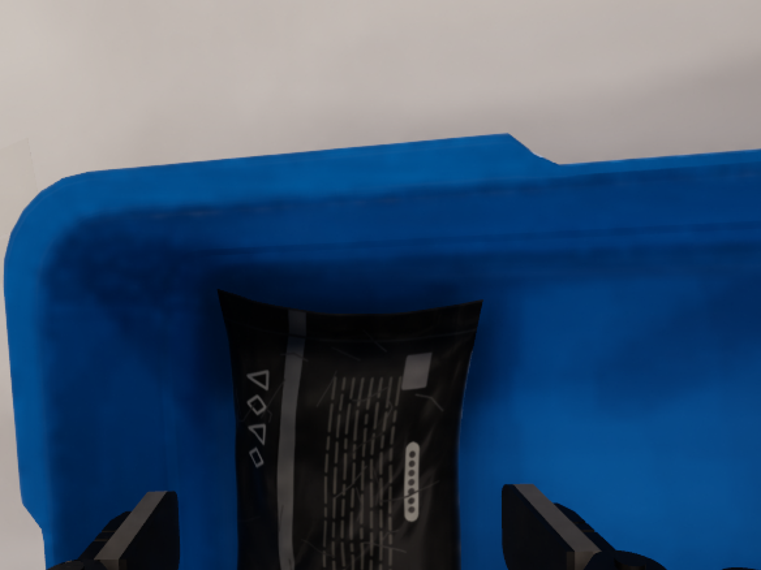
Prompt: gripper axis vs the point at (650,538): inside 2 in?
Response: no

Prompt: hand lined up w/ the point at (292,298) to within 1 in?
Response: no

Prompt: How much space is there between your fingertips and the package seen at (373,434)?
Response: 0.9 in

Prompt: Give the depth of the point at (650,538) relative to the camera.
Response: 6.6 in

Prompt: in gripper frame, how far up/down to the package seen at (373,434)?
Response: up by 0.8 in

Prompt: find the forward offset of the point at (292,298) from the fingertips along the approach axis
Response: 1.7 in

